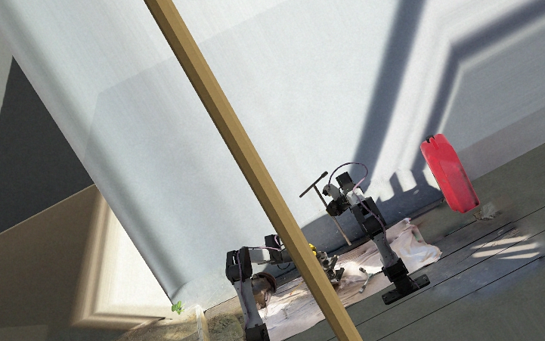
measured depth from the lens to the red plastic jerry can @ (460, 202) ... 13.5 feet
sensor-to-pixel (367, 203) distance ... 11.8 feet
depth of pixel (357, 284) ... 13.2 feet
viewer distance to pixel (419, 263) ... 12.9 feet
